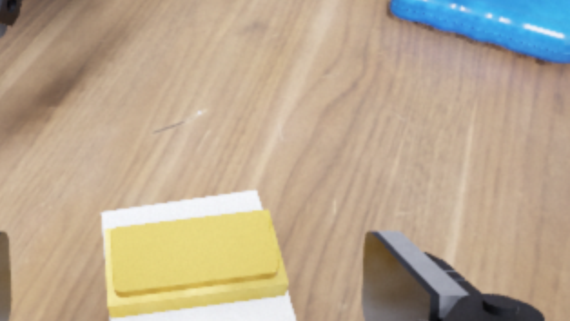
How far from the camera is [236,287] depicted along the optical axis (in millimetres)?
214

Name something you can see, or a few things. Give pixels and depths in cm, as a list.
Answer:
- small yellow block (235,262): 21.5 cm

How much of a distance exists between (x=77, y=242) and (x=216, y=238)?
11.7cm

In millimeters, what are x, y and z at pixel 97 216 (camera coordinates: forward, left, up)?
(312, 101, -30)

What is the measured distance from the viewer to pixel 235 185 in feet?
1.104

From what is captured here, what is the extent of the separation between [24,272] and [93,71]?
5.93 inches

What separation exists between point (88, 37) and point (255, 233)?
24.9 centimetres

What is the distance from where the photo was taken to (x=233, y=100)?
0.379m

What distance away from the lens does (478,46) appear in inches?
17.24

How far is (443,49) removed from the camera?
432 mm

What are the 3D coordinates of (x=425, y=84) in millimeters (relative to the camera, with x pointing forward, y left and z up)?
(407, -89, 50)

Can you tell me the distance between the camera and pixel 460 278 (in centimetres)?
12.5

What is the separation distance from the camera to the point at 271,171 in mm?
346

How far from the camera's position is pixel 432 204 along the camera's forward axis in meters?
0.345

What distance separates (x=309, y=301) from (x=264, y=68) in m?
0.168
